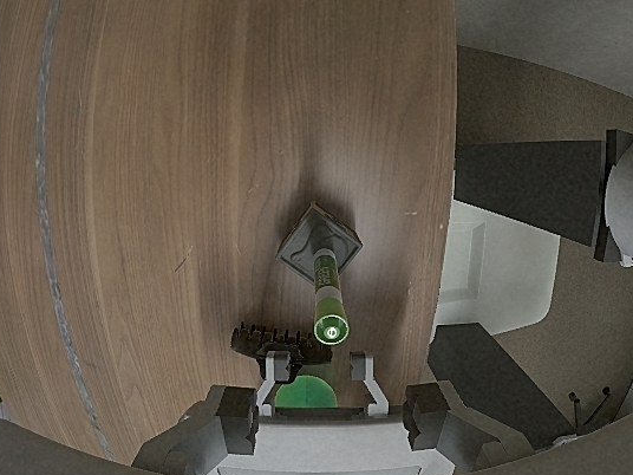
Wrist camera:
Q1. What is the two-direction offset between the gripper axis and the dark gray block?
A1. 1.2 cm to the left, then 1.6 cm up

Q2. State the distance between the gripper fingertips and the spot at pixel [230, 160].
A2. Approx. 26.0 cm

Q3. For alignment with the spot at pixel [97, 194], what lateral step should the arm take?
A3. 24.7 cm to the left

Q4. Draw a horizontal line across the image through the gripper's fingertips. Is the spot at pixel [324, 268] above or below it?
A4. Above

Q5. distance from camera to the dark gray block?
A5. Approx. 28.0 cm

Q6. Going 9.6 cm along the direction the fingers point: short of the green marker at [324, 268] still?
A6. Yes

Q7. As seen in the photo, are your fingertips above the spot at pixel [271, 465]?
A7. Yes

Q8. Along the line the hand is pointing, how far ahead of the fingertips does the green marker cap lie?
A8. Approx. 6.0 cm

